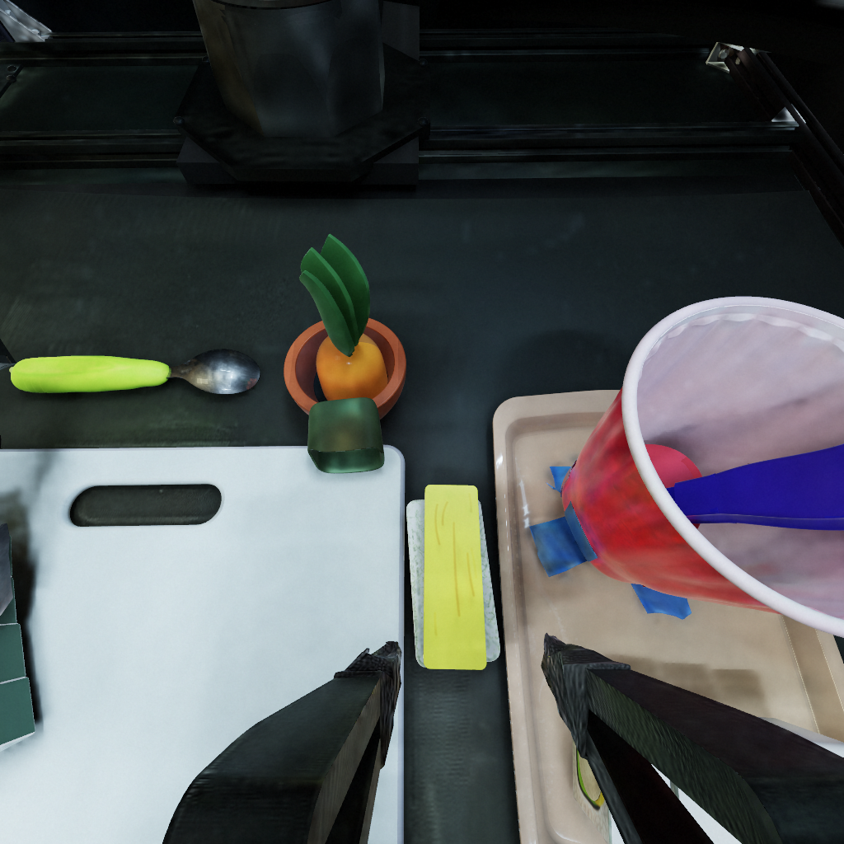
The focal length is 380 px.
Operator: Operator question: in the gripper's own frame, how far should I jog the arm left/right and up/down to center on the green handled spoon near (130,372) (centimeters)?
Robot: 18.9 centimeters to the left, 9.8 centimeters up
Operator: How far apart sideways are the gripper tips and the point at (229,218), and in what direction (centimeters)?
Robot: 16.9 centimeters to the left
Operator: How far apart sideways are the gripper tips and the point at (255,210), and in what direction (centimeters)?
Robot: 14.9 centimeters to the left
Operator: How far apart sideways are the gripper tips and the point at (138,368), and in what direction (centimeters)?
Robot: 18.5 centimeters to the left
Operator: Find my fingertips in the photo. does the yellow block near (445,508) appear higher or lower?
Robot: higher
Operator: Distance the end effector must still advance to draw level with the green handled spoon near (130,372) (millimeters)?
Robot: 107 millimeters
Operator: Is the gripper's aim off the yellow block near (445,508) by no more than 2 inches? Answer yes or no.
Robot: yes
